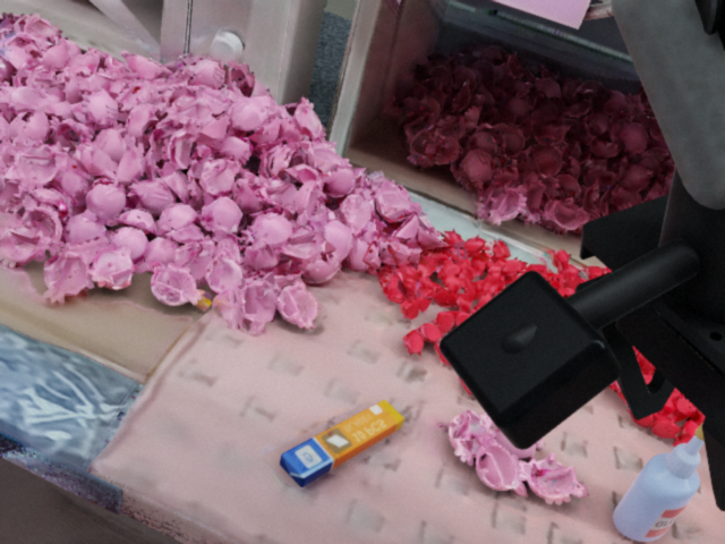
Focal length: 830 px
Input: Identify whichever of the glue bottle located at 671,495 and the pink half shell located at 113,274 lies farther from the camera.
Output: The pink half shell
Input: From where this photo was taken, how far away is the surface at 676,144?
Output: 25 cm
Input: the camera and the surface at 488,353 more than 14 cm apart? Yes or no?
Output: Yes
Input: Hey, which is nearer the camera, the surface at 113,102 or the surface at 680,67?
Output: The surface at 680,67
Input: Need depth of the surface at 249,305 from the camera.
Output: 54 cm
